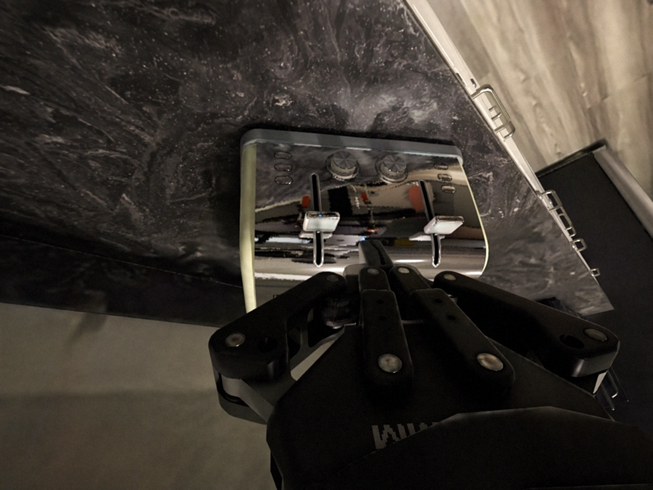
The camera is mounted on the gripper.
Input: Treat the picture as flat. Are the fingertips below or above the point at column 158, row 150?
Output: below
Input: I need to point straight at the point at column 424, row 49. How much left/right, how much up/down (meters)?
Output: right 0.071 m, then up 0.131 m
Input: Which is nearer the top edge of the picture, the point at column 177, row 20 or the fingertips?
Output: the point at column 177, row 20
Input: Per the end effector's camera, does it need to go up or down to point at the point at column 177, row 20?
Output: up
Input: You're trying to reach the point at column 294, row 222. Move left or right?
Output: left
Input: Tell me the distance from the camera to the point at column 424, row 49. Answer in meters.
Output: 0.276 m
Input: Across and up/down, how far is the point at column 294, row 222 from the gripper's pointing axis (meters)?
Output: left 0.051 m, then down 0.017 m
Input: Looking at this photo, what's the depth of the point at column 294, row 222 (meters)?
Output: 0.278 m
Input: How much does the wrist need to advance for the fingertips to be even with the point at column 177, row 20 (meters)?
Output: 0.137 m
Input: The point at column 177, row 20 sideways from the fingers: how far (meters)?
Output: left 0.140 m
